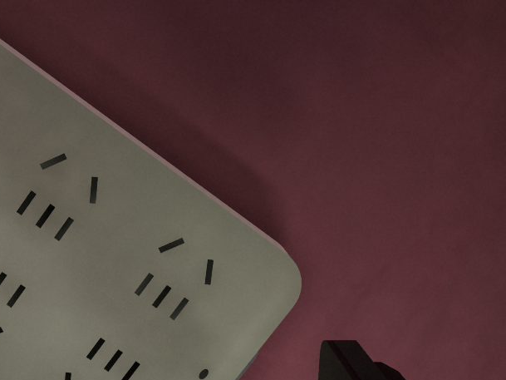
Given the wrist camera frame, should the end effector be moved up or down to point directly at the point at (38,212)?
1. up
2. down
1. up
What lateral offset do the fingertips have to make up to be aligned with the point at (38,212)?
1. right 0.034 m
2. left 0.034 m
2. left 0.034 m
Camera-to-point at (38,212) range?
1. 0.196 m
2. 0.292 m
1. 0.196 m
